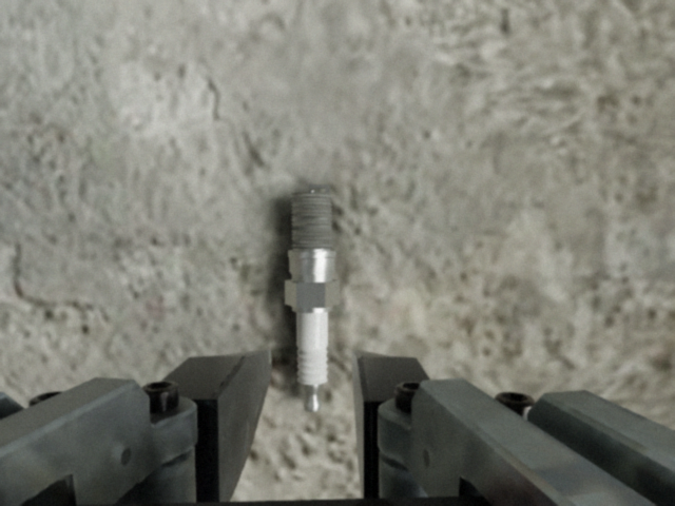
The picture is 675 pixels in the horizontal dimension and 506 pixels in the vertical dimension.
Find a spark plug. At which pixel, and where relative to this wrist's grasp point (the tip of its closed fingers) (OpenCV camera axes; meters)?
(317,285), offset (0.001, -0.020, 0.018)

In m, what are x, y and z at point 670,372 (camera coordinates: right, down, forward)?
(0.119, 0.043, 0.170)

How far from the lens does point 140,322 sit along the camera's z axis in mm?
169

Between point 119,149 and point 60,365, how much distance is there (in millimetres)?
80

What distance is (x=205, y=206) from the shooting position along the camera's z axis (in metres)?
0.167

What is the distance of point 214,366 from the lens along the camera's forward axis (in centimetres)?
9.2

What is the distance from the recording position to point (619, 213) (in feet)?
0.549

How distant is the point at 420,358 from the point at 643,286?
0.083 metres

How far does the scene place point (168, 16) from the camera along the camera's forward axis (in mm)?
164

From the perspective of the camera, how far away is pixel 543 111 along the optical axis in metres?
0.166

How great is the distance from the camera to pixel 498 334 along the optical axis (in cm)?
16.9

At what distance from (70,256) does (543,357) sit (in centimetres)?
17.2

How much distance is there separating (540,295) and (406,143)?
72 millimetres

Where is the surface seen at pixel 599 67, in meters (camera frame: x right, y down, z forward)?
(0.091, -0.064, 0.165)

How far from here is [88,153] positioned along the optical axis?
0.166 m
